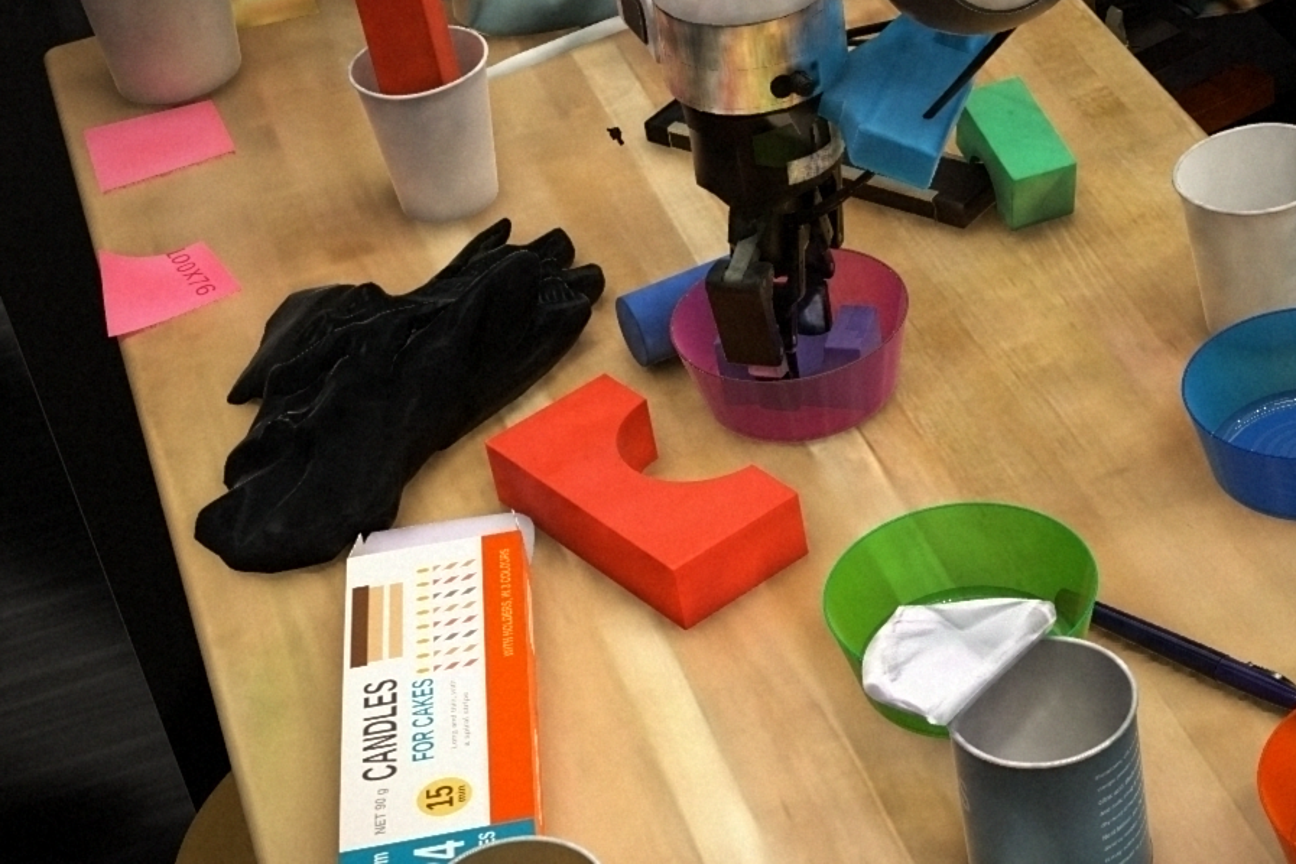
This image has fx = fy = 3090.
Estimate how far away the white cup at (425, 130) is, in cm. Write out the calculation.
Real span ≈ 6.5 cm
Endpoints: (377, 142), (491, 114)
Span in pixels = √((491 - 377)² + (142 - 114)²) = 117 px
Distance from the camera = focal length · real span / span in pixels = 3090 · 6.5 / 117 = 171.7 cm
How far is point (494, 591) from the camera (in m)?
1.411
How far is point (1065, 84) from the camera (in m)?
1.757
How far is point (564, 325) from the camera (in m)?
1.592
